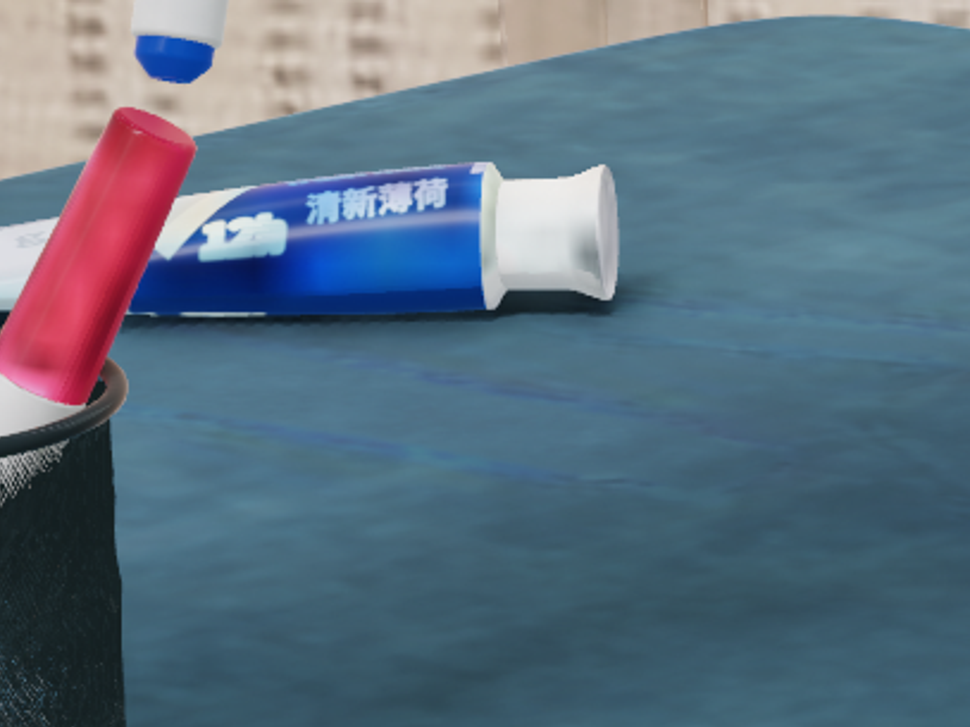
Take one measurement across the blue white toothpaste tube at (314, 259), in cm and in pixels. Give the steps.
Real size ≈ 3.1 cm
Endpoints: (311, 178), (317, 314)
Size in pixels = √((317 − 311)² + (314 − 178)²) = 136 px
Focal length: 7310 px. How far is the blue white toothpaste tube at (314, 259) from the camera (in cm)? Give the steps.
Depth = focal length × real size / size in pixels = 7310 × 3.1 / 136 = 166.6 cm
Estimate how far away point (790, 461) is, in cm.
157.2
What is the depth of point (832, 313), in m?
1.690
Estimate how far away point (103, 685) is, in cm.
128.1
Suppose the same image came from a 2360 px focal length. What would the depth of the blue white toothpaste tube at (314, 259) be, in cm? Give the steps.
Depth = focal length × real size / size in pixels = 2360 × 3.1 / 136 = 53.8 cm
